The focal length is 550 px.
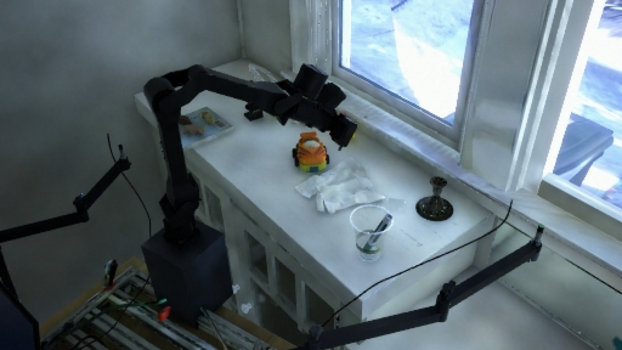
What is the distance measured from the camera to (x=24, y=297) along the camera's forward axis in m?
1.972

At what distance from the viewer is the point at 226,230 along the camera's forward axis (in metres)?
1.745

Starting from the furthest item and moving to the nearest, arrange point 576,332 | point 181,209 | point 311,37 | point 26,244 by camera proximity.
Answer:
1. point 26,244
2. point 311,37
3. point 576,332
4. point 181,209

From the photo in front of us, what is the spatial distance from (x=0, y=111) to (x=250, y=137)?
0.749 m

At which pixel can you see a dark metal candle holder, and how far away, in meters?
(436, 202), 1.352 meters

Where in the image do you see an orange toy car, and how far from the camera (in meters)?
(311, 150), 1.498 meters

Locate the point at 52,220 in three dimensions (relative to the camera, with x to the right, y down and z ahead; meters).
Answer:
(-0.675, 0.119, 1.428)

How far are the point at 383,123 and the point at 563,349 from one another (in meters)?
0.739

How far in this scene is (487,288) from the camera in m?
1.453

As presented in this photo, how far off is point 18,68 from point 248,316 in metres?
1.064

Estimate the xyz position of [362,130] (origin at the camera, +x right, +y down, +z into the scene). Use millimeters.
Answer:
(158, -135, 1668)

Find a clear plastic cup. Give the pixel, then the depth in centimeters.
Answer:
[367,240], 118.7 centimeters

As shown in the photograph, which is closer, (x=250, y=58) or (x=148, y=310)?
(x=148, y=310)

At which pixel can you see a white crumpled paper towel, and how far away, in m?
(350, 165), 1.521 m

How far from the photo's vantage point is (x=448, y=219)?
135.2cm

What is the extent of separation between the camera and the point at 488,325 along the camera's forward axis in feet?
4.457

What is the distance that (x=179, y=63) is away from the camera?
1939mm

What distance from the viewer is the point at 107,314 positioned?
1.422 metres

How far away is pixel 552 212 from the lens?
125.8 cm

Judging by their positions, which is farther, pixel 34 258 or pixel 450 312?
pixel 34 258

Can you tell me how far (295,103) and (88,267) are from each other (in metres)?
1.306
